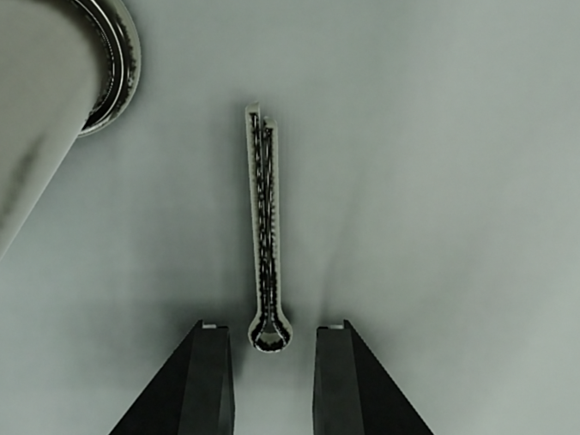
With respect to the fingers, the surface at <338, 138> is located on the right.
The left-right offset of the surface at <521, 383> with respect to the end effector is 2.1 inches to the right.
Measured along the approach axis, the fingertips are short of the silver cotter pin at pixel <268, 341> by 0.2 inches.
